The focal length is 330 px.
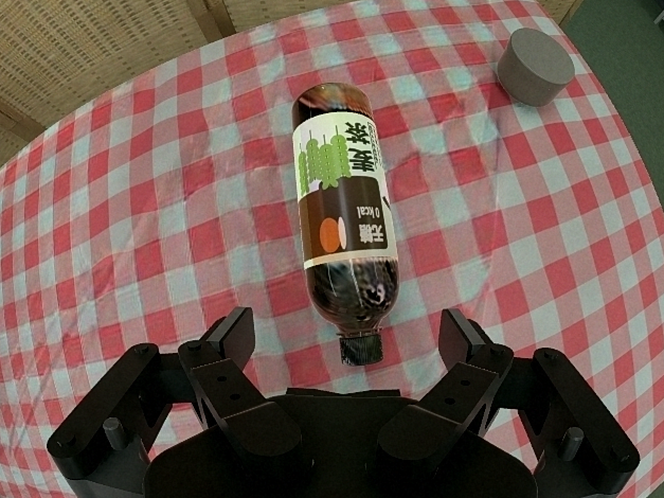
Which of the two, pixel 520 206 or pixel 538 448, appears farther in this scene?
pixel 520 206

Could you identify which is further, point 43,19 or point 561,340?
point 43,19

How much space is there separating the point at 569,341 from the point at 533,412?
0.217m

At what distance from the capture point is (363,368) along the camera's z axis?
0.251 meters

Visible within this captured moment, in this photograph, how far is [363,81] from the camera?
0.296 m

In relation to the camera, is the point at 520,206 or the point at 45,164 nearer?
the point at 520,206

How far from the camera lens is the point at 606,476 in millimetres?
41

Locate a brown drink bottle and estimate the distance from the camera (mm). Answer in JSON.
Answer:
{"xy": [350, 141], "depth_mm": 213}

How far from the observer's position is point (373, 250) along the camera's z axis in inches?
7.94

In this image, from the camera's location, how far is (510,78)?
0.858 feet

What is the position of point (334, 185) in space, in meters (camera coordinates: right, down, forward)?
(0.001, -0.040, 0.207)

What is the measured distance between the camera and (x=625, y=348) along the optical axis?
236 mm

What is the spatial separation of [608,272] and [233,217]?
1.198 feet

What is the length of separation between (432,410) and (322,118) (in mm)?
199

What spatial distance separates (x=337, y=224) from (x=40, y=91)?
0.672 metres

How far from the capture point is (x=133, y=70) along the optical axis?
497 millimetres

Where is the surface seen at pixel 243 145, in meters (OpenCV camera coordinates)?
(-0.082, -0.095, 0.289)

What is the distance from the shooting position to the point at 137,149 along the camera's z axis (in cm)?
29.7
